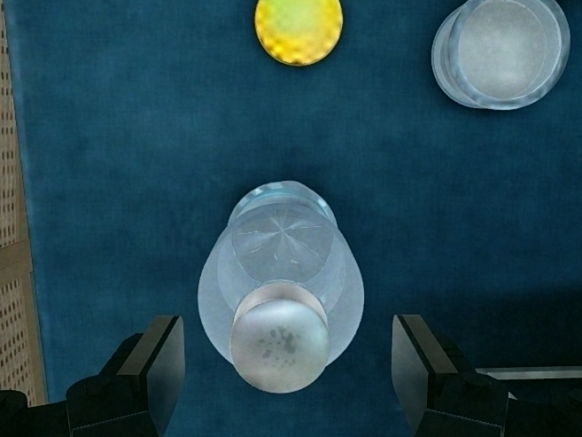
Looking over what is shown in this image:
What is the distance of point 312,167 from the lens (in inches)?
12.23

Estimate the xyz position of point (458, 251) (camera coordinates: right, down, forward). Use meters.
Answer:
(0.102, 0.020, 0.322)

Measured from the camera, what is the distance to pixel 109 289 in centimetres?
32.4

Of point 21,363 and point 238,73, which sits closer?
point 238,73

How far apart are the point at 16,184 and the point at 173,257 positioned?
76.2cm

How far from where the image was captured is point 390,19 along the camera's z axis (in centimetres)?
29.5

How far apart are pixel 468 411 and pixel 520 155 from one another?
0.25 metres

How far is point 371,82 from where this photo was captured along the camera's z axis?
30.1cm

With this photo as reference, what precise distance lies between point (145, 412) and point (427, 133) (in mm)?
255

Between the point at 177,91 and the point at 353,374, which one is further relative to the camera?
the point at 353,374

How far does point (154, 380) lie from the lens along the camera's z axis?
0.12 metres

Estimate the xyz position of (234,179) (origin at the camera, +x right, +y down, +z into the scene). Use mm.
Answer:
(-33, -23, 312)

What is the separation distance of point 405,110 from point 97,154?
0.18 metres

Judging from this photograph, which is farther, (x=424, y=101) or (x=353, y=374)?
(x=353, y=374)

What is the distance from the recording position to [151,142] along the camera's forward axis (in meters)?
0.31

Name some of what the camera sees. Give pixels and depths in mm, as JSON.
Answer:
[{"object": "clear water bottle", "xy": [305, 226], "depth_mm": 186}, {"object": "easel", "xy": [555, 370], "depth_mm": 333}, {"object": "yellow round lid", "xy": [313, 8], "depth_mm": 285}]

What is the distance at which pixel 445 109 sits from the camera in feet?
1.00

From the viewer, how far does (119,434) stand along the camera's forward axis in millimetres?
84
